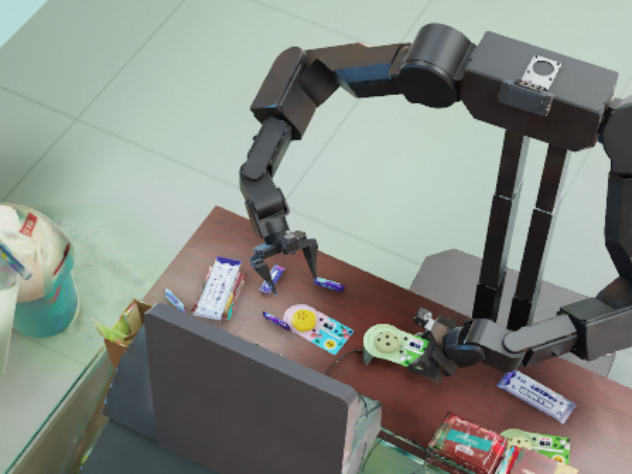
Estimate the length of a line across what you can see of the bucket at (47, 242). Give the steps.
Real size ≈ 40.8 cm
Edges: (13, 204), (59, 332)
Size in the image = √((59 − 13)² + (332 − 204)²) = 136 px
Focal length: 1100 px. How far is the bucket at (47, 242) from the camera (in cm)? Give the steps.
Distance from the camera = focal length × real size ÷ size in the image = 1100 × 40.8 ÷ 136 = 330.0 cm
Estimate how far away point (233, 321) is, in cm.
244.3
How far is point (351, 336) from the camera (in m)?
2.434
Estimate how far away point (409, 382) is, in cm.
237.7
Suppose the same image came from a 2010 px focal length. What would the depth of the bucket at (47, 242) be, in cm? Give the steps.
Distance from the camera = focal length × real size ÷ size in the image = 2010 × 40.8 ÷ 136 = 603.0 cm
